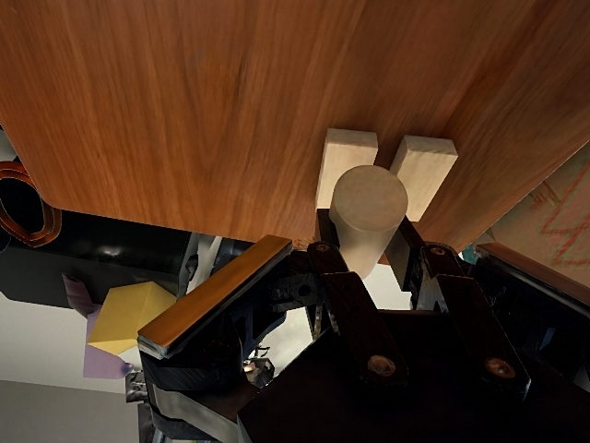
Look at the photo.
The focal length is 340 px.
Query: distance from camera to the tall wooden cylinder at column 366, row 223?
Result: About 139 mm.
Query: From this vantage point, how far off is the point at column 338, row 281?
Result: That's 99 mm.
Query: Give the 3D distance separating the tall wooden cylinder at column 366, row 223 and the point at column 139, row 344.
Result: Roughly 93 mm.
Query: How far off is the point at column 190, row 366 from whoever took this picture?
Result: Approximately 76 mm.
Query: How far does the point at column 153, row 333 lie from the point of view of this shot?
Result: It's 78 mm away.
